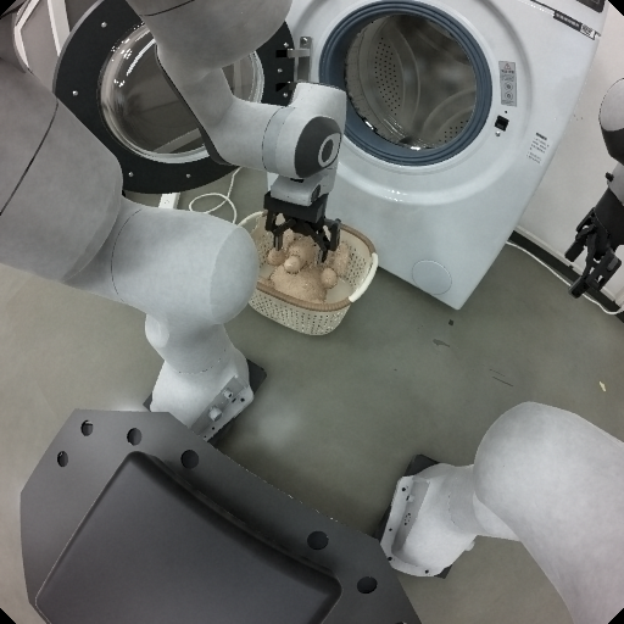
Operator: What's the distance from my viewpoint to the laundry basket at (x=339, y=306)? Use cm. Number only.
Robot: 51.1
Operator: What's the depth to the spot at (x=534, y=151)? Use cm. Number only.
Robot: 33.1
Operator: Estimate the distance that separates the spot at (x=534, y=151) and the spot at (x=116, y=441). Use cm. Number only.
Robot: 78.7
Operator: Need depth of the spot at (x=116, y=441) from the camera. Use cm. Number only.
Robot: 34.3
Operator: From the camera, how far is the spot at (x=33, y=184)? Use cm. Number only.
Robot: 9.2
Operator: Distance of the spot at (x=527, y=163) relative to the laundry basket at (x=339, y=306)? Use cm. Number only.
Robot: 41.6
